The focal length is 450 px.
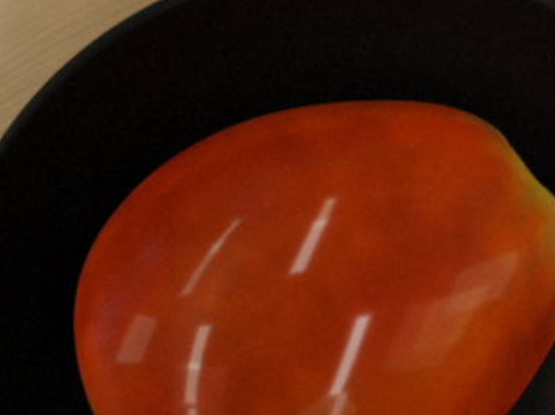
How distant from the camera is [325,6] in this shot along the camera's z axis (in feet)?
0.22

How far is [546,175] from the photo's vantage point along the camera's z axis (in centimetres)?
8.5

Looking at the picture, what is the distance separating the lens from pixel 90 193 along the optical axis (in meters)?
0.09

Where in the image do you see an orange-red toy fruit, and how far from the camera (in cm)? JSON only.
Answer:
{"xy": [257, 289], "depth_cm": 4.9}

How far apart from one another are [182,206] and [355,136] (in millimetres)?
24

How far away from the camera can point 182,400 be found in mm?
50

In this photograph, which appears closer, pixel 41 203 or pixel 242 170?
pixel 242 170

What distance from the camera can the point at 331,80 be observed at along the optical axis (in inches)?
3.43

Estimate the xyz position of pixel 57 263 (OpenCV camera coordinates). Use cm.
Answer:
(-5.0, 1.1, 9.5)

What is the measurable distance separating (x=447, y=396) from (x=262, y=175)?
0.04m

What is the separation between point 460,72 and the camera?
3.01 inches

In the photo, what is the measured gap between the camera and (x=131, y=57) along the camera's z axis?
70mm

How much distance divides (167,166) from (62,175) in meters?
0.03

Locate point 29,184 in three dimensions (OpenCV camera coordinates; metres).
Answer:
(-0.048, -0.005, 0.079)

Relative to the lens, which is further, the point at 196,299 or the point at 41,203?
the point at 41,203

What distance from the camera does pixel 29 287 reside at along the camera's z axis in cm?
9.1
